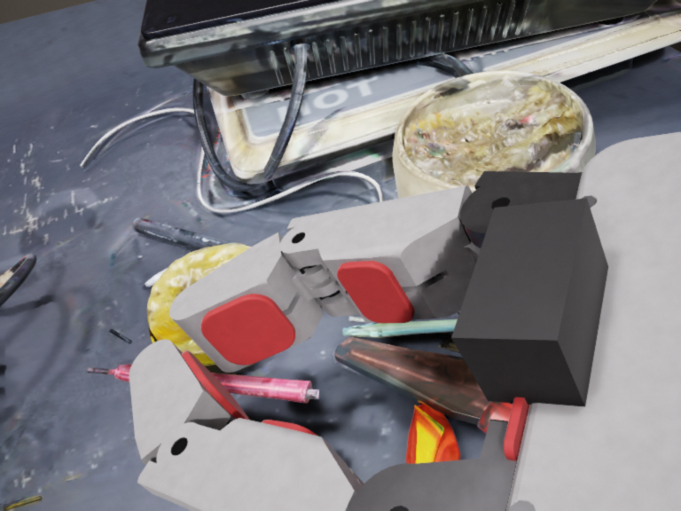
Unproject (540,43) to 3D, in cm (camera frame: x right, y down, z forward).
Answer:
(11.9, -12.6, 37.6)

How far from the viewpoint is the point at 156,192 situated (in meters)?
0.429

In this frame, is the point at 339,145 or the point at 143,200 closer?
the point at 339,145

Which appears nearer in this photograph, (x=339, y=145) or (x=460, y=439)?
(x=460, y=439)

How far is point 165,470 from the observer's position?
0.182m

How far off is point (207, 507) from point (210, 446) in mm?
19

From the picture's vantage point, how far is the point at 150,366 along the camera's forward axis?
0.737 ft

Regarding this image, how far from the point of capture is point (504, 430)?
14.1 cm

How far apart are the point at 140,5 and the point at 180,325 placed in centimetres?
50.6

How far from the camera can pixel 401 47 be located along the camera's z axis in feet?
1.128

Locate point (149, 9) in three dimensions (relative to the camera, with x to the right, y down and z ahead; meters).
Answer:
(-0.099, -0.127, 0.327)

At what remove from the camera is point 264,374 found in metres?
0.314

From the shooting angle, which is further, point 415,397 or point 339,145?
point 339,145

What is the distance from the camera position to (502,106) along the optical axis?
1.101 ft

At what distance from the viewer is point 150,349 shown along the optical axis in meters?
0.233

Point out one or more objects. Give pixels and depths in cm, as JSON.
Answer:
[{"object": "black marker pen", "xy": [149, 229], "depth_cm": 39.1}, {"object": "pink precision screwdriver", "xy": [285, 389], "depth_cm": 24.4}, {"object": "thin white wire", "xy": [322, 176], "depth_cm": 38.2}]

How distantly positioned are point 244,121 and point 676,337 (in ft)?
0.943

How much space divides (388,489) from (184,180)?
0.328 metres
